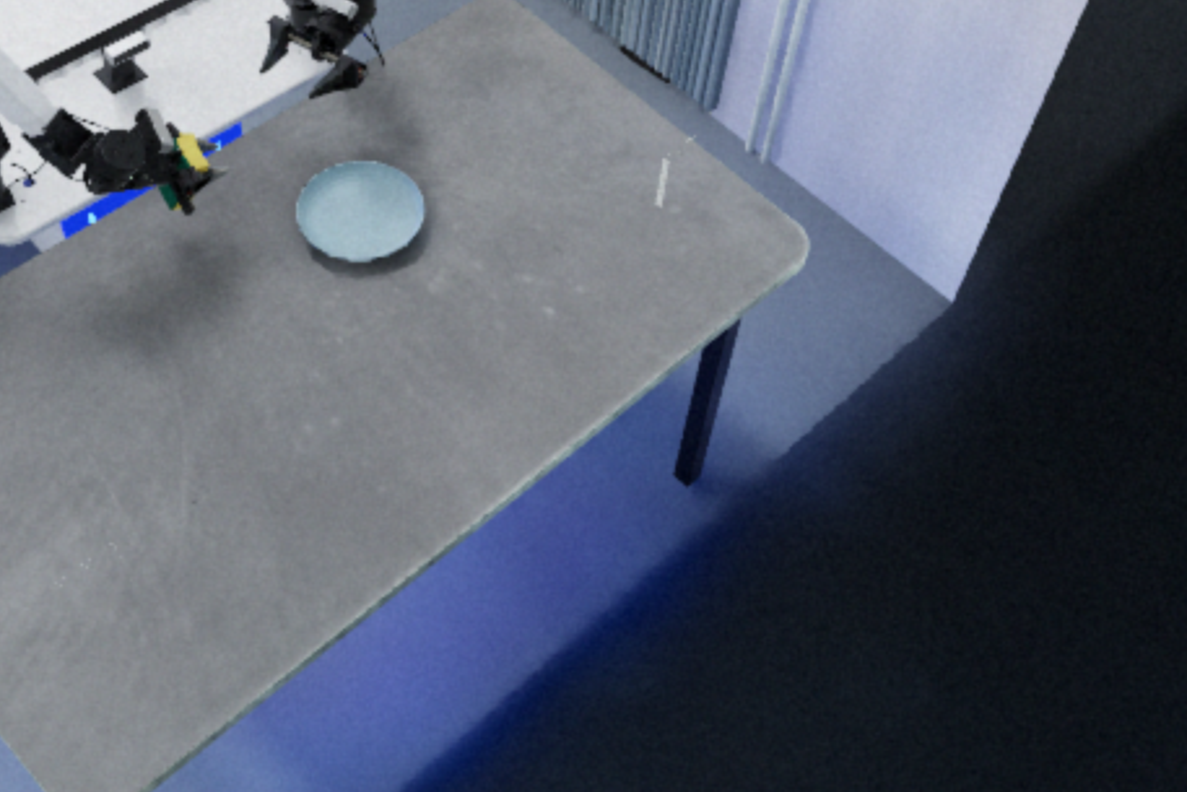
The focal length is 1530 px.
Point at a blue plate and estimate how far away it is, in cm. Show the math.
Location: (377, 206)
Endpoints: (296, 211), (423, 211)
Span in the image = 423 - 296 = 127 px
Real span ~ 19.5 cm
Distance from the camera = focal length * real span / span in the image = 1530 * 19.5 / 127 = 234.9 cm
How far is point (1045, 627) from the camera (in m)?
2.928
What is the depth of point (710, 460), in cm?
307.0
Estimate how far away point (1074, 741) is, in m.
2.799
